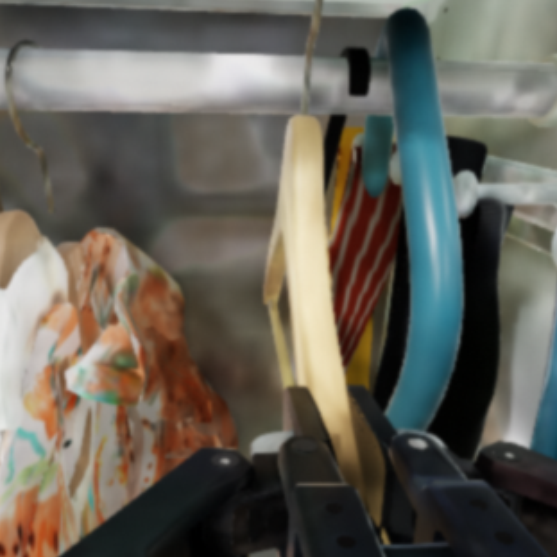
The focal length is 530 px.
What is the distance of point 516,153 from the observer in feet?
1.104

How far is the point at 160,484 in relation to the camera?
0.331ft

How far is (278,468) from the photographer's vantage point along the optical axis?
0.391 ft

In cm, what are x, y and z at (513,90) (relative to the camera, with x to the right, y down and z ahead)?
(11.3, -8.8, 28.3)

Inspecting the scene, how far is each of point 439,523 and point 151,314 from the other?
0.450 metres

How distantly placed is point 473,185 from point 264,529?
181 millimetres

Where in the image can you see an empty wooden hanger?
(316, 303)

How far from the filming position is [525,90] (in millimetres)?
284

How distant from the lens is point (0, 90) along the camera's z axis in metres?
0.242

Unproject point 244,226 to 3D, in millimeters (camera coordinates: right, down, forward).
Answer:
(-38, -48, 562)

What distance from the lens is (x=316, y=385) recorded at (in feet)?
0.519

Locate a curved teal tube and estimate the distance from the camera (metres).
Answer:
(421, 145), 0.216 metres

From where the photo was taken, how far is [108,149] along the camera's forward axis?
516mm

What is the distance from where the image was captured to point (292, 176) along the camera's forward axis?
21.6 centimetres
